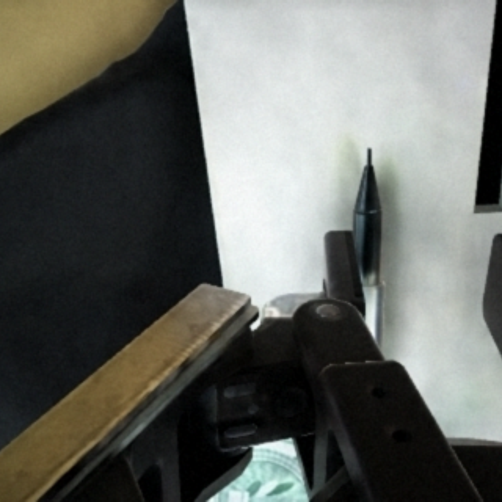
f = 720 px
> Which way, and how far, should the hand shift sideways to be centered on the surface at (x=405, y=107)?
Left 0.3 cm.
> Which way, and how far, should the hand shift sideways to be centered on the surface at (x=465, y=109)?
Right 1.1 cm.
> Which way, and how far, should the hand shift sideways to be centered on the surface at (x=389, y=40)?
Left 0.8 cm.
> Along the approach direction, how far must the gripper still advance to reach the surface at (x=465, y=109)?
1.7 cm.
> Homework: given the wrist camera view, must the robot's hand move up or down to point directly at the surface at (x=405, y=107)?
Up.
